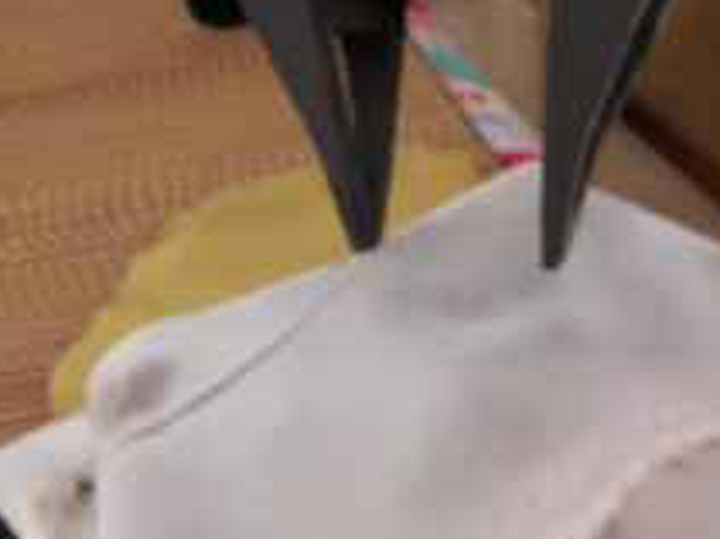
Question: In the actual world, point (66, 503) is how far from point (325, 370) (cm)?
Answer: 10.5

Question: Is point (390, 69) less than 40 centimeters out from the lens? Write 1 for yes and 0 for no.
Answer: 1

Question: Tell which is farther away: point (325, 370) or point (93, 66).
Answer: point (93, 66)

Question: Can you estimate how far point (383, 278) is from point (151, 63) (cm)?
Answer: 79.3

Question: Please determine how far apart point (684, 414) and point (390, 69) are. [cm]
Answer: 13.0

